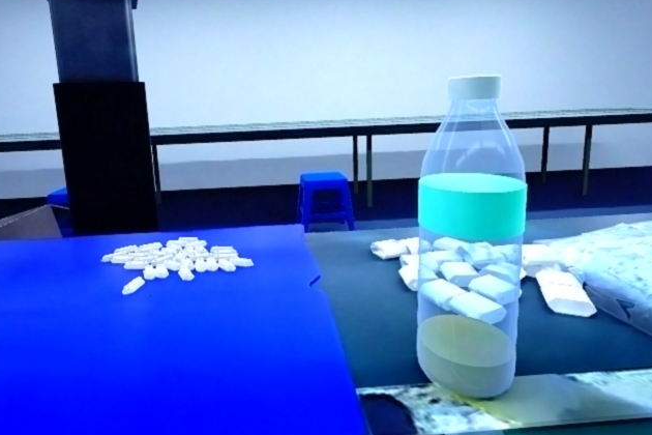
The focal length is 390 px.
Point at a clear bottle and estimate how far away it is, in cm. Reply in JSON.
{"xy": [453, 329], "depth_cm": 24.1}
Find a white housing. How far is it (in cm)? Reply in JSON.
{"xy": [564, 302], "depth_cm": 35.9}
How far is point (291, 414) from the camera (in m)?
0.229
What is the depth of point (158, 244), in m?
0.535
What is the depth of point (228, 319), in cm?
34.7
